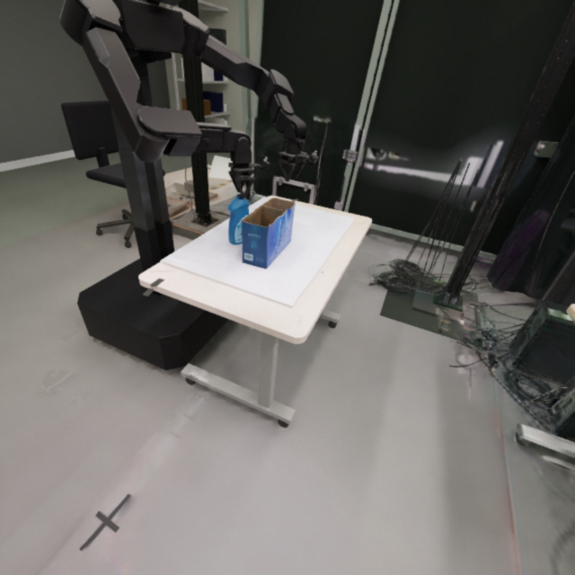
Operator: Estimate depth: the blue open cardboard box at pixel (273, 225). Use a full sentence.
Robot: The depth at the blue open cardboard box at pixel (273, 225) is 1.06 metres.
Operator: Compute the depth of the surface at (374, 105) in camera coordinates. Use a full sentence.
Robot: The surface at (374, 105) sits 2.47 metres from the camera.
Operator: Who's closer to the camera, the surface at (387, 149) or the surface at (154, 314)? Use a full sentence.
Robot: Between the surface at (387, 149) and the surface at (154, 314), the one closer to the camera is the surface at (154, 314).
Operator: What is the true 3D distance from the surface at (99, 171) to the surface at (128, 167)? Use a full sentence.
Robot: A straight line from the surface at (99, 171) to the surface at (128, 167) would be 1.34 metres long.
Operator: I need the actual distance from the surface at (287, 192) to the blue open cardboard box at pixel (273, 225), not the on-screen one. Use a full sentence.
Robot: From the surface at (287, 192) to the blue open cardboard box at pixel (273, 225) it is 2.22 metres.
